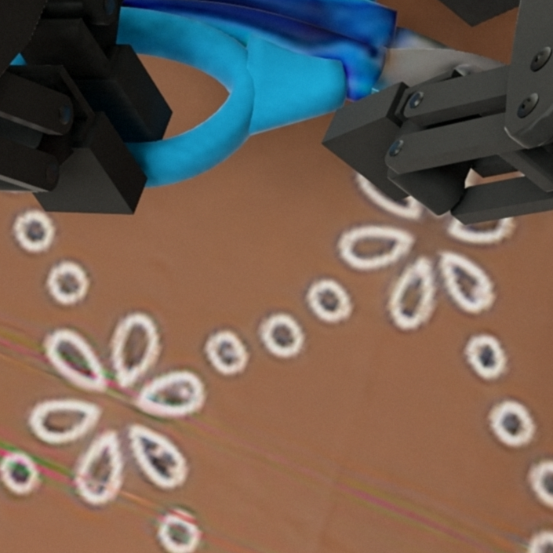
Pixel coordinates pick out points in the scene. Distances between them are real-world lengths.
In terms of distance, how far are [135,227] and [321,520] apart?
0.071 meters

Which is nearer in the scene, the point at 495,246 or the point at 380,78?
the point at 380,78

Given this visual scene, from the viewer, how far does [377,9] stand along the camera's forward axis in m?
0.542

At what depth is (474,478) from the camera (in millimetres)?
581

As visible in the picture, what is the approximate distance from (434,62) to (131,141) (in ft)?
0.188

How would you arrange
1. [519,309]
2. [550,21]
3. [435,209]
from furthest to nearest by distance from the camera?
[519,309], [435,209], [550,21]

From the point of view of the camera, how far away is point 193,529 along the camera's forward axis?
0.586 m

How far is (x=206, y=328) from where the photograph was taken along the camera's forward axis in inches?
23.39

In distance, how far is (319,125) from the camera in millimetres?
600

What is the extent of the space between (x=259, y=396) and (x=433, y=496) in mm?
40

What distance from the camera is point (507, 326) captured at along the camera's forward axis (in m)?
0.586

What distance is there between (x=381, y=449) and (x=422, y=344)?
2.2cm

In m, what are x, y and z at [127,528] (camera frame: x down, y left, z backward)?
(0.049, 0.029, -0.588)

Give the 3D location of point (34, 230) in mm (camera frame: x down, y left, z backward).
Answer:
(-9, 49, -603)

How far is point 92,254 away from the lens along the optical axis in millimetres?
600

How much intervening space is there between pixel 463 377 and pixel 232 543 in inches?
2.19

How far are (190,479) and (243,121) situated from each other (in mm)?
90

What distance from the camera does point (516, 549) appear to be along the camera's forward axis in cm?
58.1

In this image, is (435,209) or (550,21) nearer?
(550,21)

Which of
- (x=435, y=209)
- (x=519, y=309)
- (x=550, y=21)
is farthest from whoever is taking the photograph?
(x=519, y=309)

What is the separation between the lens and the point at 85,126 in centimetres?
50.6

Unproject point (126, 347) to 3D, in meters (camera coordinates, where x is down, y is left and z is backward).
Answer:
(0.014, 0.030, -0.595)
